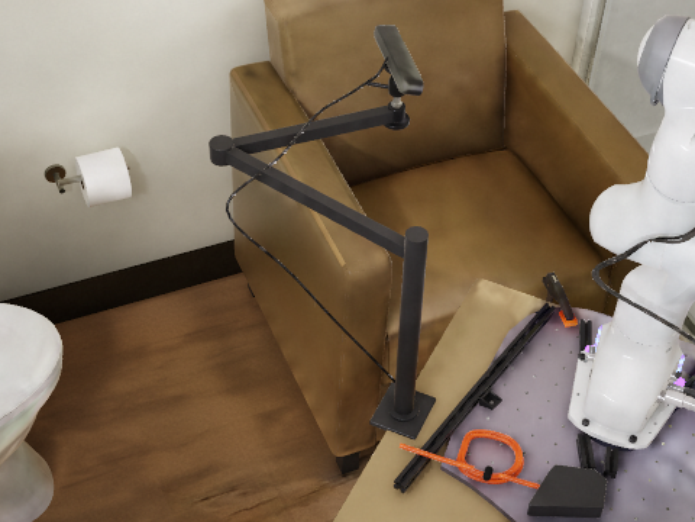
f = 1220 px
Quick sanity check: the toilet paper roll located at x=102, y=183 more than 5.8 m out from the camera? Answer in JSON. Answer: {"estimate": false}
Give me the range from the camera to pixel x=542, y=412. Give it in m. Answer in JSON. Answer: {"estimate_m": 2.05}
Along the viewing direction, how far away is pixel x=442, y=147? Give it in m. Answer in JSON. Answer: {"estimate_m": 2.98}
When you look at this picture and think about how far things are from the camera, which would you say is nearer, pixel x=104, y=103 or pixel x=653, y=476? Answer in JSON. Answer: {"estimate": "pixel x=653, y=476"}
